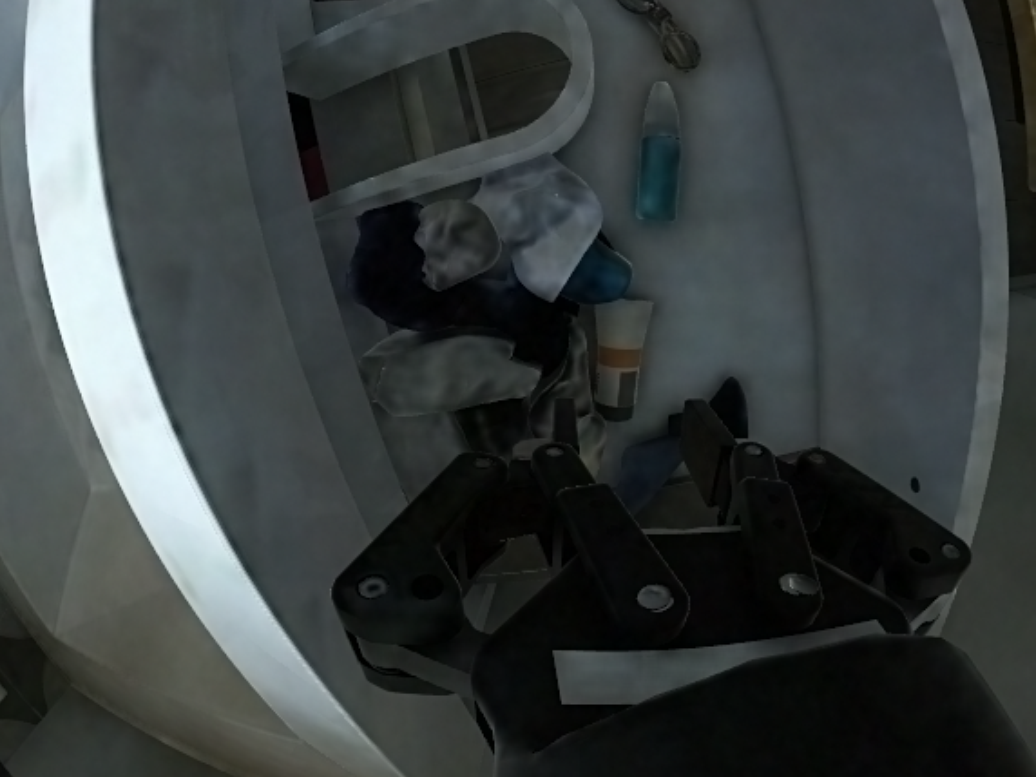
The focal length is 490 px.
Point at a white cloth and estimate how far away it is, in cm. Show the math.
Location: (569, 221)
Edges: (505, 246), (592, 189)
Size in pixels = √((592 − 505)² + (246 − 189)²) = 104 px
Physical size ≈ 6.2 cm
Depth = focal length × physical size ÷ size in pixels = 490 × 6.2 ÷ 104 = 29.2 cm
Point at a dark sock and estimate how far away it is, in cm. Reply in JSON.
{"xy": [518, 310], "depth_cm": 31.1}
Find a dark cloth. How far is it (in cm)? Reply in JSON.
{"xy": [392, 250], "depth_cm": 29.1}
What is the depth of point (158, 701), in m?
0.198
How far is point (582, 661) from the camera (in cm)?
6.5
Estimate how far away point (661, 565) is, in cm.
7.7
